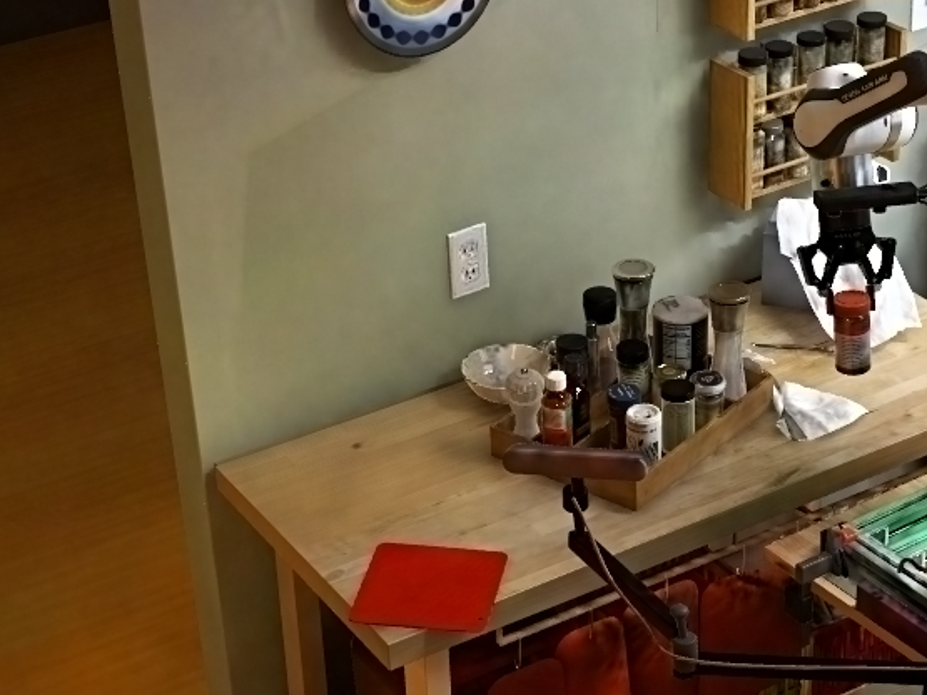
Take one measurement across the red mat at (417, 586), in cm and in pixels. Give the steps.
True span ≈ 18.7 cm
Edge pixels: (362, 582), (497, 593)
Span in the image = √((497 - 362)² + (593 - 582)²) = 135 px
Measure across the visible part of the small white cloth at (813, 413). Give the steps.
True span ≈ 12.0 cm
Edge pixels: (773, 402), (848, 424)
Span in the image = √((848 - 773)² + (424 - 402)²) = 78 px
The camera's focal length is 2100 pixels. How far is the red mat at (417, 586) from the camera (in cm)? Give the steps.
Distance from the camera = focal length × true span / span in the image = 2100 × 18.7 / 135 = 290.9 cm
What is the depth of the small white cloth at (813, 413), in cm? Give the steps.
Distance from the camera = focal length × true span / span in the image = 2100 × 12.0 / 78 = 323.1 cm
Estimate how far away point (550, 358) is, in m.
3.328
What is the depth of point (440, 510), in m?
3.011
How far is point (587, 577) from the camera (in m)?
2.887
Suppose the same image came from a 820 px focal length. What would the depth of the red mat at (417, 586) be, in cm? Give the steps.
Distance from the camera = focal length × true span / span in the image = 820 × 18.7 / 135 = 113.6 cm
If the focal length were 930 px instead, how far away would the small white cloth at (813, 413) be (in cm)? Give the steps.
Distance from the camera = focal length × true span / span in the image = 930 × 12.0 / 78 = 143.1 cm
